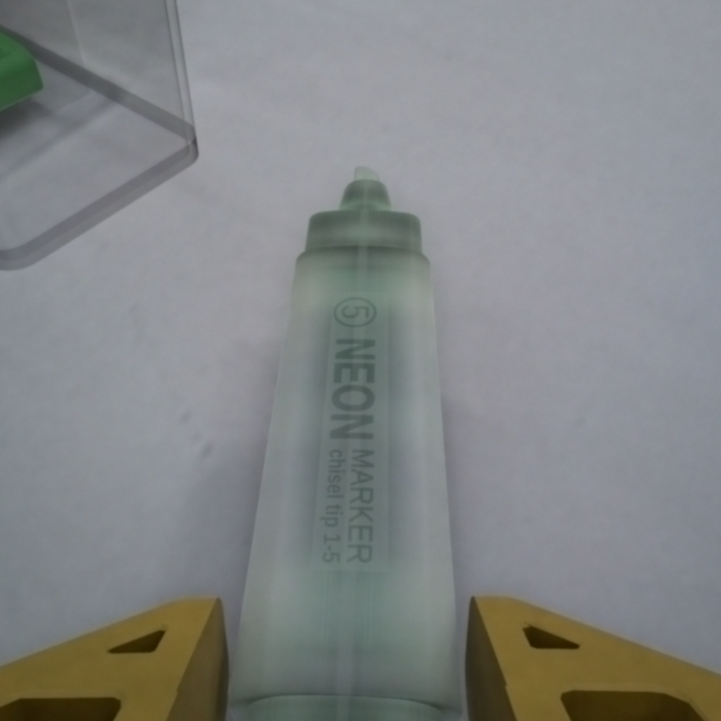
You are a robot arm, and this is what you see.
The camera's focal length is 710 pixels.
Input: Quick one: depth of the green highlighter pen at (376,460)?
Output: Around 93 mm.
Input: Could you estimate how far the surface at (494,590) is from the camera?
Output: Around 120 mm.
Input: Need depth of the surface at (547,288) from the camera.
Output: Around 159 mm.
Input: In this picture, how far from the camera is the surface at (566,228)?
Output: Around 170 mm.
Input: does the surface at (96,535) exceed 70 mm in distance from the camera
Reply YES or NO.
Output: YES.
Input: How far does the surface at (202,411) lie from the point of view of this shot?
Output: Around 140 mm.
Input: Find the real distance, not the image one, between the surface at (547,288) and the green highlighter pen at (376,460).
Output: Around 83 mm.
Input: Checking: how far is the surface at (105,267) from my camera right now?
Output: Around 163 mm.
